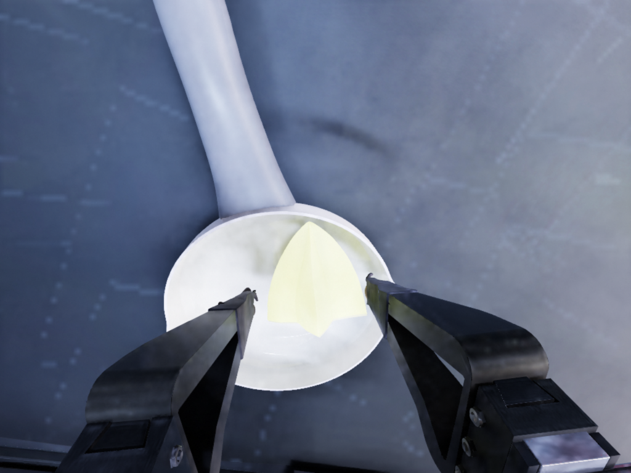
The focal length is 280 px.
- point (71, 56) along-axis offset from the jaw tips: 25 millimetres
- point (71, 56) vert. offset from the gripper axis, wrist cam: up: 104 millimetres
- point (383, 250) lateral position vs fingertips: right: 46 millimetres
